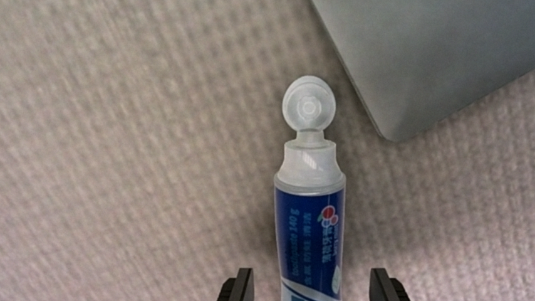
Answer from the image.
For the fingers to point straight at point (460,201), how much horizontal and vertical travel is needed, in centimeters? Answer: 9.3 right, 3.3 up
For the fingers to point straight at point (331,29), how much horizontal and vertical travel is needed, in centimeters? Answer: 0.9 right, 12.9 up
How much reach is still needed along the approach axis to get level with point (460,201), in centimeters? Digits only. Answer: 3.5
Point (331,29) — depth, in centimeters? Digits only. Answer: 15.3
